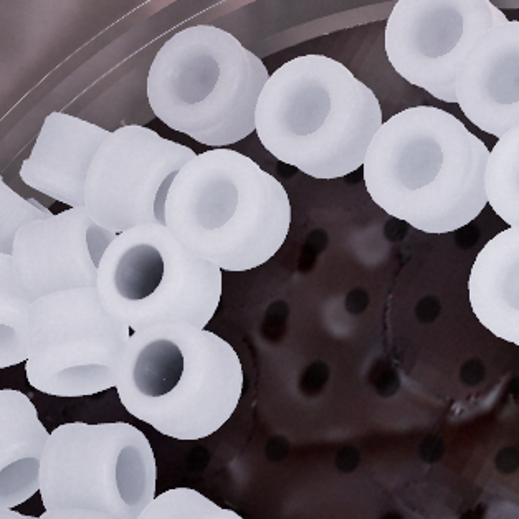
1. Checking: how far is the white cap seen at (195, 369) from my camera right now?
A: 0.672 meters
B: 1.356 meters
A
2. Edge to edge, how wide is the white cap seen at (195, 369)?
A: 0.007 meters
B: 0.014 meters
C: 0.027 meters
C
